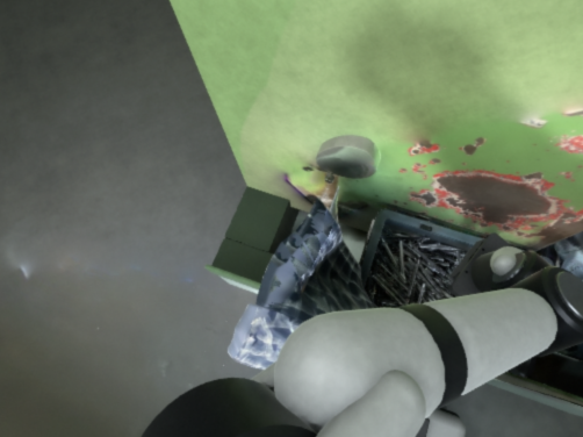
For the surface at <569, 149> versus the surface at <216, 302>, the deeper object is the surface at <216, 302>.
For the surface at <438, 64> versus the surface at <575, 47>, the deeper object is the surface at <438, 64>.
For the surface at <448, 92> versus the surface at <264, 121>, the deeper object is the surface at <264, 121>.
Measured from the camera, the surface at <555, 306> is 25.3cm away.
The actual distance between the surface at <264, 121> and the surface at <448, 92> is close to 26.1cm.
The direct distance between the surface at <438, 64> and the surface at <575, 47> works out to 10.1cm.
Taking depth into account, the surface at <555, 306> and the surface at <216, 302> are 139.6cm apart.
